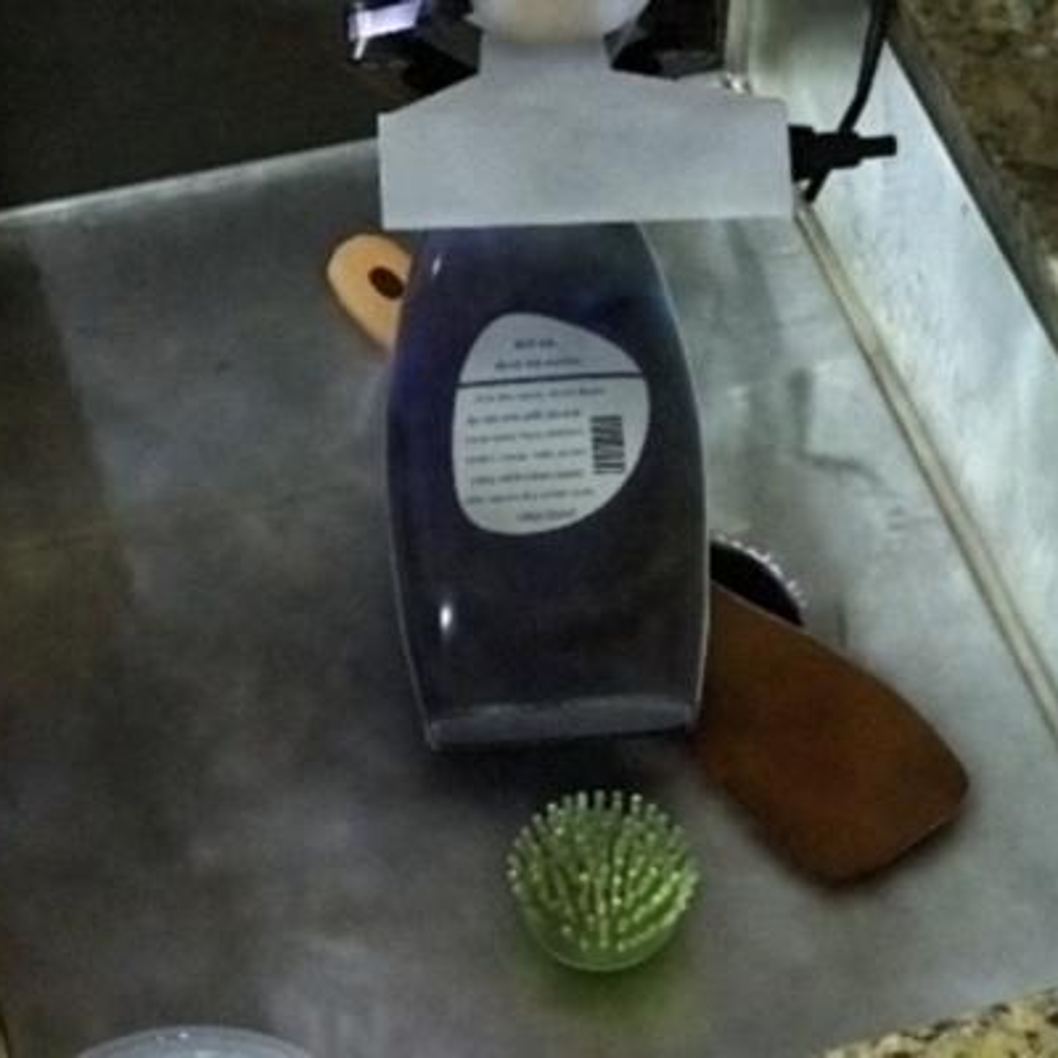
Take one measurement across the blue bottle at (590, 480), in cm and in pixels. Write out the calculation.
Physical size ≈ 11.2 cm
Opposite edges: (386, 493), (706, 473)
Size in the image = sqrt((706 - 386)^2 + (493 - 473)^2) = 321 px
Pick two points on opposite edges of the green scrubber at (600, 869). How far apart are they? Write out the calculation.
Physical size ≈ 6.1 cm
Opposite edges: (564, 796), (645, 957)
Size in the image = sqrt((645 - 564)^2 + (957 - 796)^2) = 180 px
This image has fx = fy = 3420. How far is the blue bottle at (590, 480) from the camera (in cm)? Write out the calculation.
Distance = focal length * physical size / size in the image = 3420 * 11.2 / 321 = 119.3 cm
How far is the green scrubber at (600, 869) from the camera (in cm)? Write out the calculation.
Distance = focal length * physical size / size in the image = 3420 * 6.1 / 180 = 115.9 cm
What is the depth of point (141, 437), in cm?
127.4
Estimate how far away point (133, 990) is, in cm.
112.5
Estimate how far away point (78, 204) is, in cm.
133.8
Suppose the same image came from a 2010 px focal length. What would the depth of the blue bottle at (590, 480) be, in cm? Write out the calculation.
Distance = focal length * physical size / size in the image = 2010 * 11.2 / 321 = 70.1 cm
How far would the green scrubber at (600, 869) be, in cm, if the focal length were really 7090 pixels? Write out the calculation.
Distance = focal length * physical size / size in the image = 7090 * 6.1 / 180 = 240.3 cm
